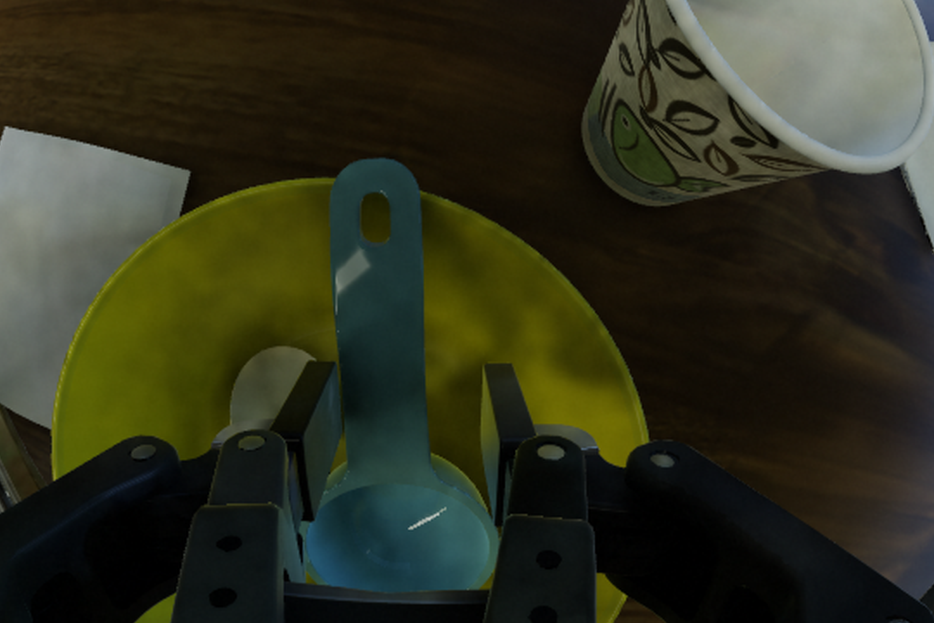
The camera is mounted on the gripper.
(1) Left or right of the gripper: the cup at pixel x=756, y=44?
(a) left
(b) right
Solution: b
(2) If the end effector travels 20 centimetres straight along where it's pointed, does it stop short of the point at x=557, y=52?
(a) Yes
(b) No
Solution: b
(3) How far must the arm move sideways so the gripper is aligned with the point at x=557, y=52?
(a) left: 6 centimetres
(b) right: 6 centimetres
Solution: b
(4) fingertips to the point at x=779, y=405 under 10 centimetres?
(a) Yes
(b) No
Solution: b
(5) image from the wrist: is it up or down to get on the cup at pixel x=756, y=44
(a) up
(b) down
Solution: a
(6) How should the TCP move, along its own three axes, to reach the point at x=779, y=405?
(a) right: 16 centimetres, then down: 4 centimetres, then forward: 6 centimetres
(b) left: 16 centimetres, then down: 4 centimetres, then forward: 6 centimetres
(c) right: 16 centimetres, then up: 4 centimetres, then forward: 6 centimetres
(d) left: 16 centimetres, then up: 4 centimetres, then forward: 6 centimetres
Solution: a
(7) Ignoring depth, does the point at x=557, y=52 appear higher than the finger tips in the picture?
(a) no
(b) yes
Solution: b
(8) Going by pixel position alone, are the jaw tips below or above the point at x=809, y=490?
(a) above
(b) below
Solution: a
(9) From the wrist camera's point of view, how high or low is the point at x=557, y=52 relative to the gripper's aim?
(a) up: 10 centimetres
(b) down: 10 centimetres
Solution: a
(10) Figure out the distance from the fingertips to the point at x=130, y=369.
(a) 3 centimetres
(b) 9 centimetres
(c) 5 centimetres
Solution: b
